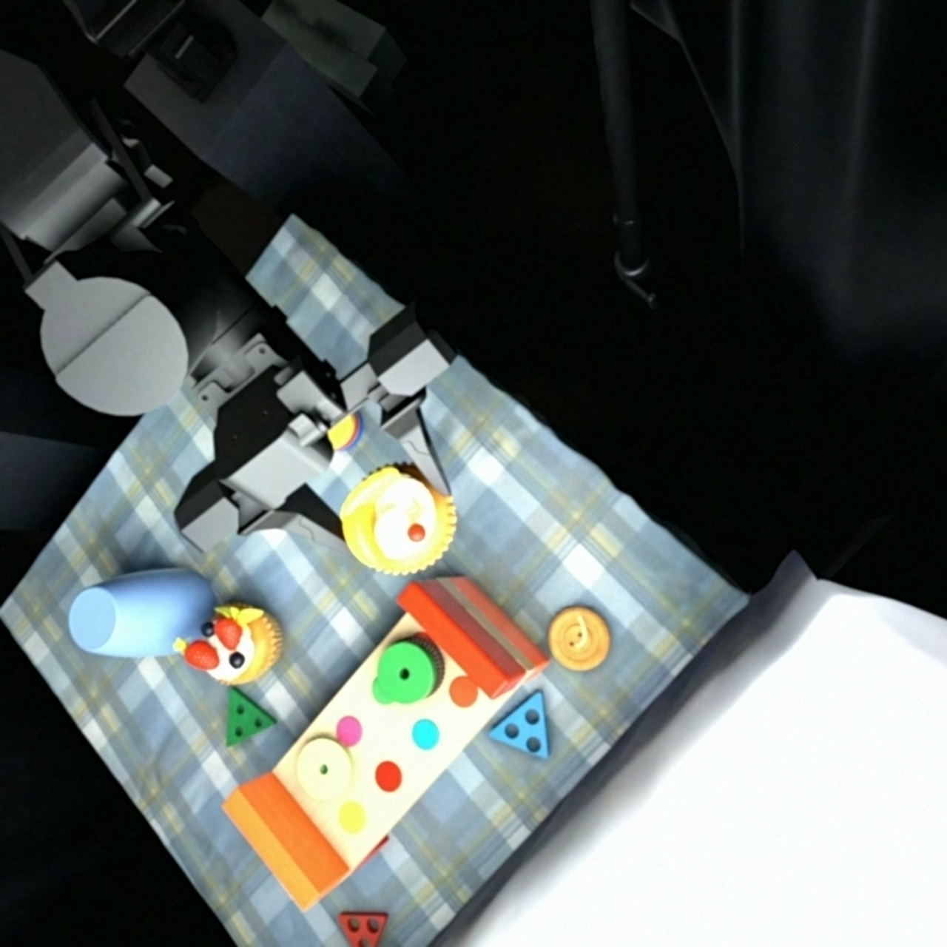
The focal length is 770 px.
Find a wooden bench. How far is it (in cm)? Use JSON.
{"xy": [385, 779], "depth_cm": 55.8}
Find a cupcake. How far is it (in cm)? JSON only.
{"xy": [393, 504], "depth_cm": 45.2}
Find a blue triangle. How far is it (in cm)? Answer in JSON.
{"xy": [518, 718], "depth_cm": 58.8}
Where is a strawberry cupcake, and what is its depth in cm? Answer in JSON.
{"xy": [234, 659], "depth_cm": 61.5}
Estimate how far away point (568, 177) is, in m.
1.43
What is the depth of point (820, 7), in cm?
49.7
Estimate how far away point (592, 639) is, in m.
0.58
